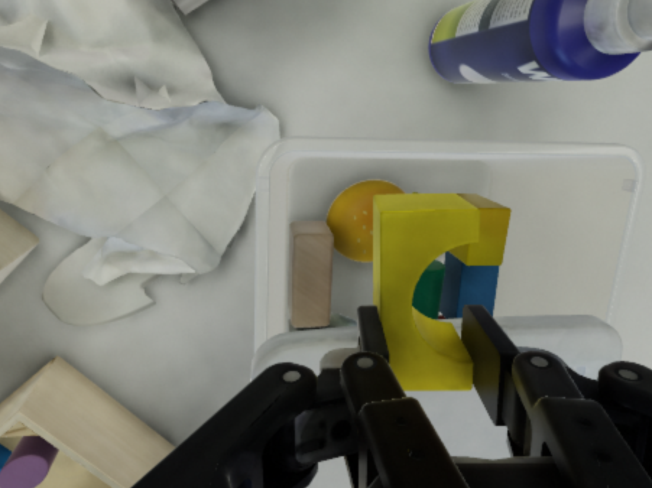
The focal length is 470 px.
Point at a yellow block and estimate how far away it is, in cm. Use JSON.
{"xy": [424, 355], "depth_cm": 14.8}
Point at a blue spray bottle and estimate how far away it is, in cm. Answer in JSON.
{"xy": [502, 23], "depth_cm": 22.4}
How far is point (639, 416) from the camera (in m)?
0.107
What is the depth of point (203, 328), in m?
0.346
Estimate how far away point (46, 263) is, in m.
0.317
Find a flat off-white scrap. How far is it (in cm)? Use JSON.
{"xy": [94, 303], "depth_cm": 32.8}
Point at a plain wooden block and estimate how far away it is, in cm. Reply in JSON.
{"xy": [315, 262], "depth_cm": 30.5}
